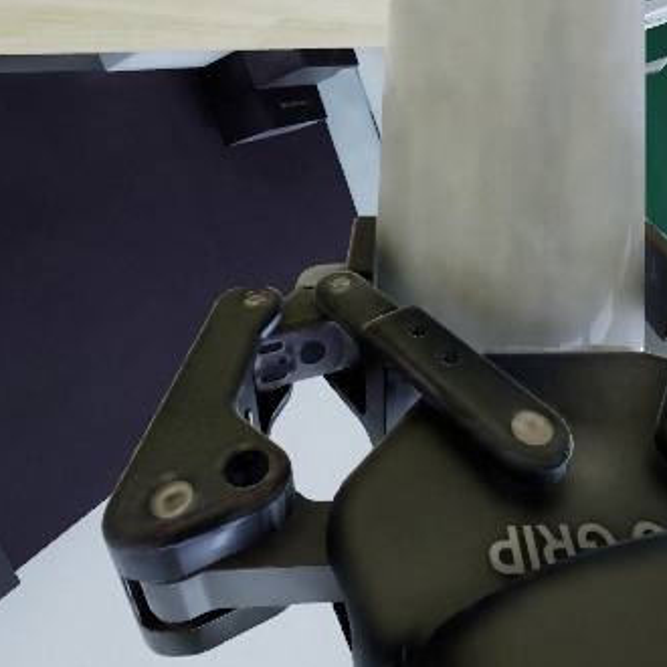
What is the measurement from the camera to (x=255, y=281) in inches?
40.45

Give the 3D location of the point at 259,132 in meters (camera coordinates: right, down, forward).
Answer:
(-0.128, -0.370, 0.885)

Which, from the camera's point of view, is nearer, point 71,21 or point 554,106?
point 554,106

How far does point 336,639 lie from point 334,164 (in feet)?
3.339

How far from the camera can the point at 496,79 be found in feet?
0.318

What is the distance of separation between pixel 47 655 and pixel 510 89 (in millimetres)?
887

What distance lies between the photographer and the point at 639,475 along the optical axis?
73 mm

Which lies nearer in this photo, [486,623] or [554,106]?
[486,623]

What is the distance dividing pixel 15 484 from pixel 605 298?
0.774 metres

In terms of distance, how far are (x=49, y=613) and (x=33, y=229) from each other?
48.1 cm

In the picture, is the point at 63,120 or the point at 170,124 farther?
the point at 170,124

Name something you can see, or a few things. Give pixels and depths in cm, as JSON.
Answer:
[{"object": "black box", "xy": [241, 124], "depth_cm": 89.7}]

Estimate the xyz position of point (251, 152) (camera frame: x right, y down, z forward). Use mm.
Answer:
(-163, -386, 1031)

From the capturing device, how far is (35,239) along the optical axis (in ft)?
2.428

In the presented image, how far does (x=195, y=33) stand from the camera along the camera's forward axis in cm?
26.4

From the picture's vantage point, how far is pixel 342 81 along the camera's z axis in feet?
4.344

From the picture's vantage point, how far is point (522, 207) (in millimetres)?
104

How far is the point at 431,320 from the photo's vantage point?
3.77 inches
